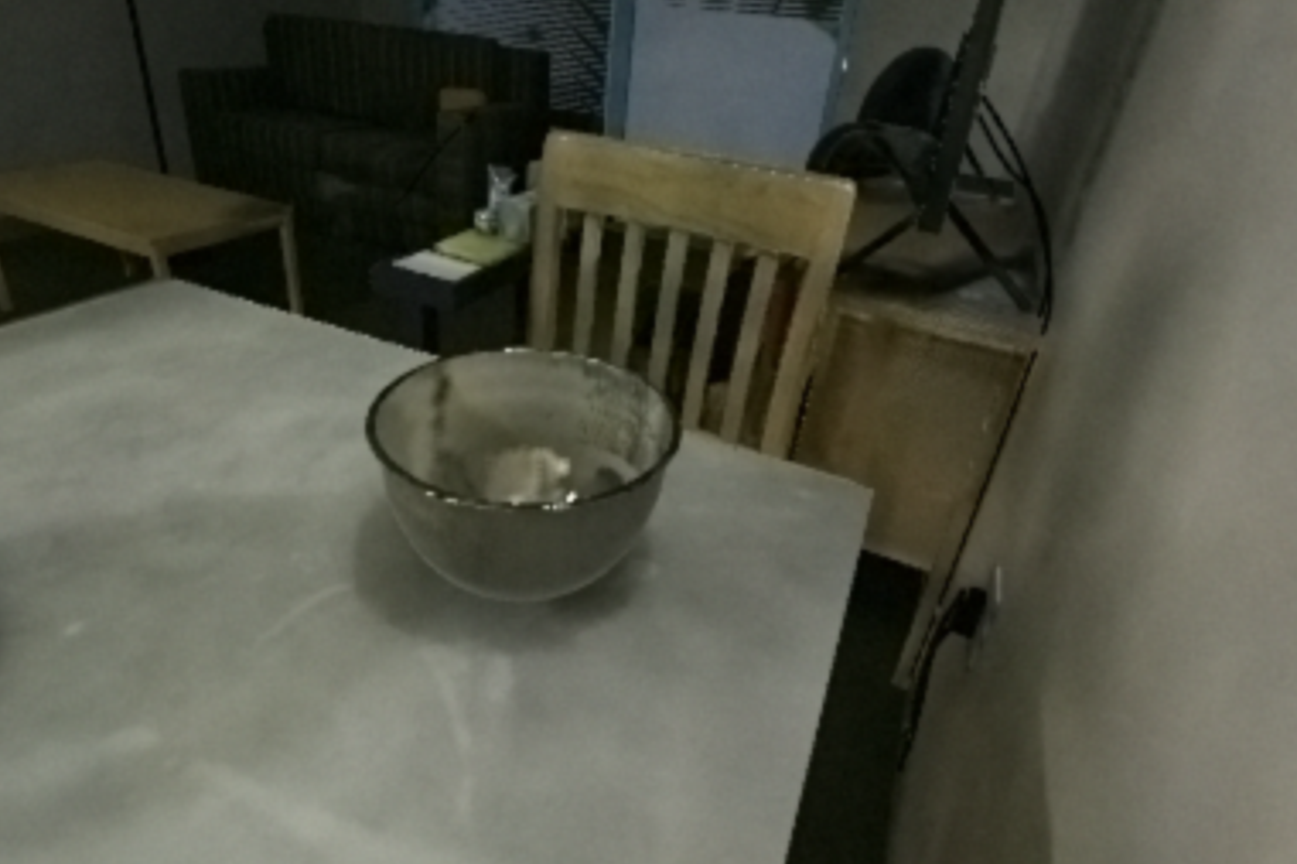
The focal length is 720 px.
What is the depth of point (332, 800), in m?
0.296
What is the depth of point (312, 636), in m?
0.368
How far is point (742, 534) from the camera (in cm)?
47.0
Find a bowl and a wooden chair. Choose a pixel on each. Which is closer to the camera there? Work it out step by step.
Bowl: pixel (595, 438), depth ≈ 47.2 cm
Wooden chair: pixel (820, 220), depth ≈ 86.8 cm
Compare the depths: 47.2 < 86.8
Closer: bowl
